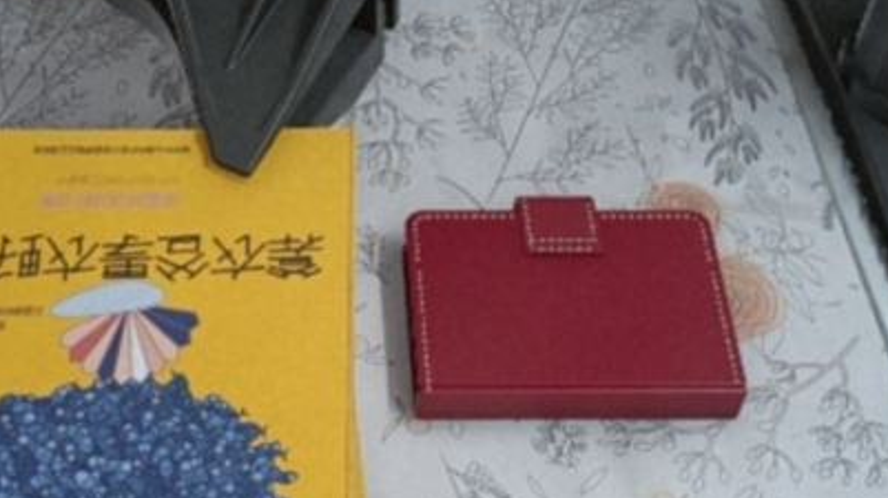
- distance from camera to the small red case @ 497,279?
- 54.5 centimetres
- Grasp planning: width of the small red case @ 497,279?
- 10.8 centimetres
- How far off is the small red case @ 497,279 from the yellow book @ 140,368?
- 15.5 centimetres
